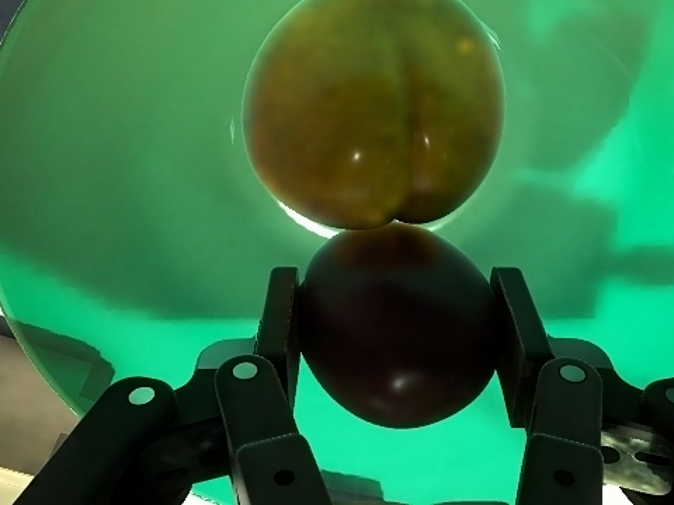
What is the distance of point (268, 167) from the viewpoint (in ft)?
0.474

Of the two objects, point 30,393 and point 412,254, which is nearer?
point 412,254

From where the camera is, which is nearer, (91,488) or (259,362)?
(91,488)

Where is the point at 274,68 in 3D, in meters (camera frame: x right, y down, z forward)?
(-0.013, -0.038, 0.139)

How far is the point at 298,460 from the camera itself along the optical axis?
4.22 inches

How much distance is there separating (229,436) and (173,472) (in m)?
0.019

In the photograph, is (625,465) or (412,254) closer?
(625,465)

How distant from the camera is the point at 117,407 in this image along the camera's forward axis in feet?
0.402

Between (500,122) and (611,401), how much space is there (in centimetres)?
6.2

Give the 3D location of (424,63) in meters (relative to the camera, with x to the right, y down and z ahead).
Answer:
(0.017, -0.037, 0.133)

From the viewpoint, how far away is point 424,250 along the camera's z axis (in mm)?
154

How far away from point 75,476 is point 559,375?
88 millimetres

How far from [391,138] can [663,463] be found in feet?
0.266

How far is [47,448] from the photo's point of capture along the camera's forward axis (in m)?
0.215

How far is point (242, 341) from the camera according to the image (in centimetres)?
14.7

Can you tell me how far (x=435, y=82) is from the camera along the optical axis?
13.3cm

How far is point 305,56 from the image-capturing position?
134 millimetres
